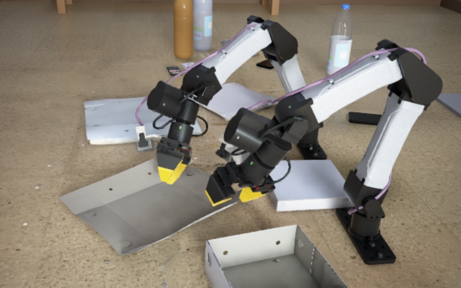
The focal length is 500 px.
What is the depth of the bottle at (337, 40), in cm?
204.8
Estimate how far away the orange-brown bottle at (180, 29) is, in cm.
225.0
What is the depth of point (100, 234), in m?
1.077
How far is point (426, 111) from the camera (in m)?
1.843
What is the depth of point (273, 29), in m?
1.216
